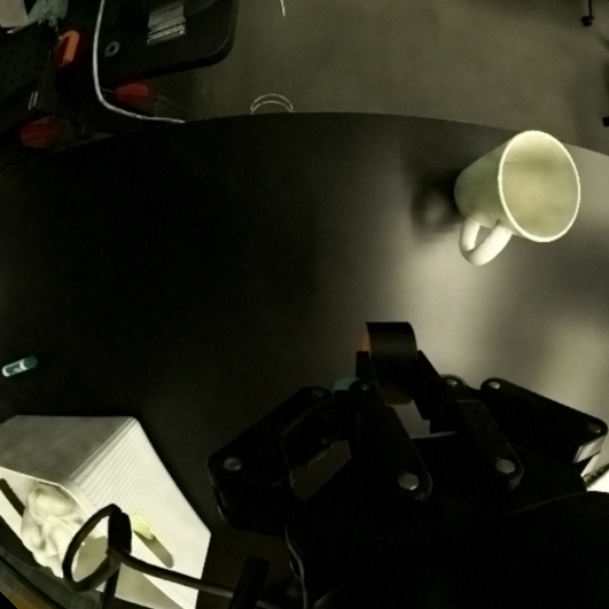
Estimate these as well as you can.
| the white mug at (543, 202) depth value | 0.205 meters |
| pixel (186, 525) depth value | 0.372 meters |
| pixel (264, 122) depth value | 0.268 meters |
